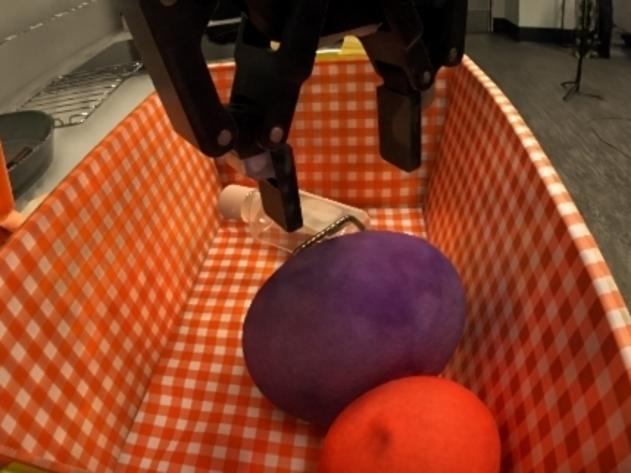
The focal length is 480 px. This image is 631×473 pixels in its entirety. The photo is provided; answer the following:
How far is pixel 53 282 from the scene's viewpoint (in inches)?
6.00

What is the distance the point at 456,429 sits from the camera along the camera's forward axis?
119 mm

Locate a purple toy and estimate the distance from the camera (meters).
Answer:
[299, 319], 0.145 meters

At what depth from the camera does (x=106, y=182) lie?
0.193 m

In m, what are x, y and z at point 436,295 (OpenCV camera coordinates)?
(0.039, 0.019, 0.151)

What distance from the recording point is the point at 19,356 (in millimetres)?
131

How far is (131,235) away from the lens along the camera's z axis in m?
0.205

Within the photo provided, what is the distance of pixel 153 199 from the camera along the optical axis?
0.228 m

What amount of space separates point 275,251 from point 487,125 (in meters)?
0.135

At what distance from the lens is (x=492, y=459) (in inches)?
4.64

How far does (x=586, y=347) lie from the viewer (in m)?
0.101

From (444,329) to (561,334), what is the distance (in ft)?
0.144

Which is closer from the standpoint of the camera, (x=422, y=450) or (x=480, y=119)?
(x=422, y=450)

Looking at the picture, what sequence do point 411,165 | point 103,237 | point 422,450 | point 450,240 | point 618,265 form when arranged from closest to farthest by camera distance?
point 422,450
point 103,237
point 411,165
point 450,240
point 618,265

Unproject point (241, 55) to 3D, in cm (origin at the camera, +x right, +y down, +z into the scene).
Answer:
(-2.5, -6.4, 16.0)

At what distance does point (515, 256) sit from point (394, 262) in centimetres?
4.2

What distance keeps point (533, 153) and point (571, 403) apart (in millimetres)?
87

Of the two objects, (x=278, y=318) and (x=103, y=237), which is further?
(x=103, y=237)
